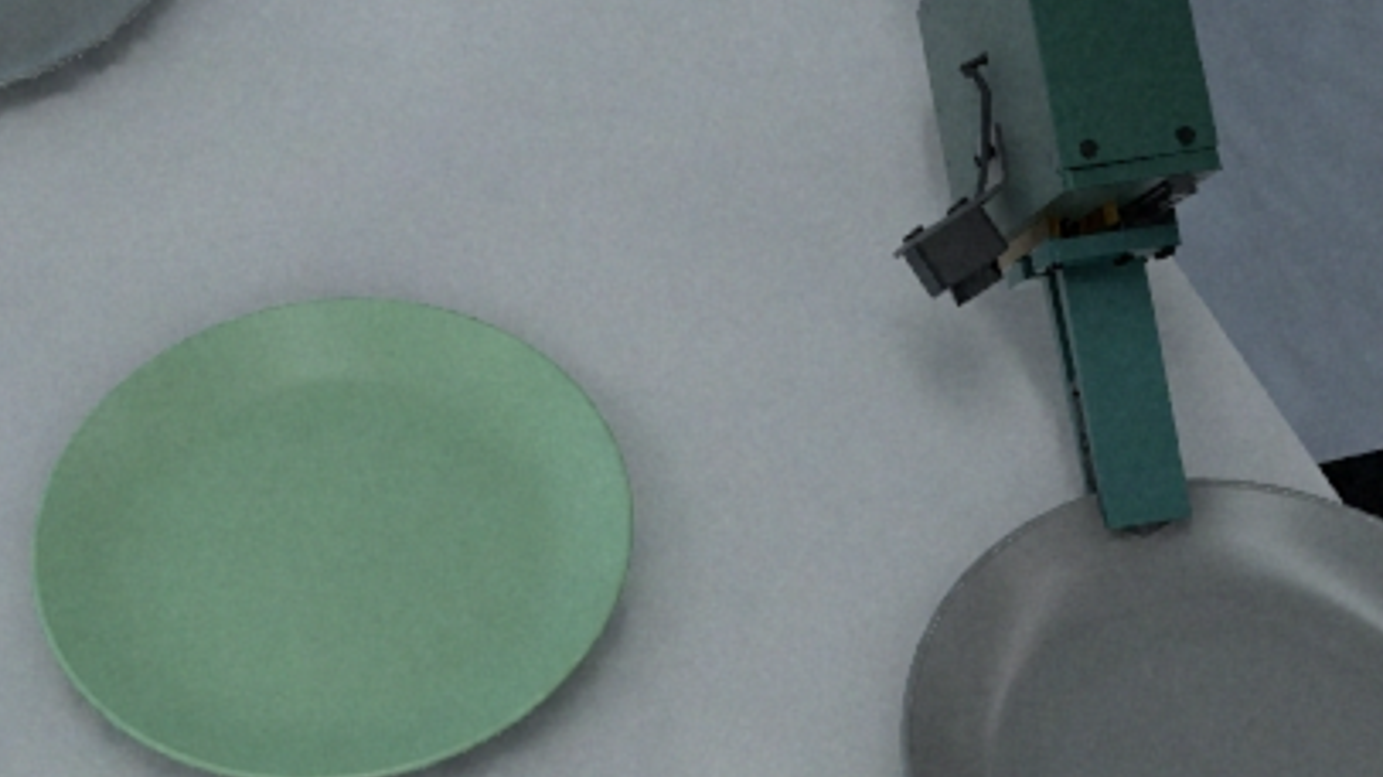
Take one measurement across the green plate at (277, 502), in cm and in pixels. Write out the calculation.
Real size ~ 18.3 cm
Edges: (30, 541), (633, 541)
Size in pixels = 633 - 30 = 603 px
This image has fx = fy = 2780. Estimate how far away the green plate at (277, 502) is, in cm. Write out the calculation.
Distance = focal length * real size / size in pixels = 2780 * 18.3 / 603 = 84.4 cm
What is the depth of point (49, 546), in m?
0.844
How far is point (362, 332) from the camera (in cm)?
90.2
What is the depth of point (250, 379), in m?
0.897
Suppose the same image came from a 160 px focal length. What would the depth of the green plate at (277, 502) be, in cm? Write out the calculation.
Distance = focal length * real size / size in pixels = 160 * 18.3 / 603 = 4.9 cm
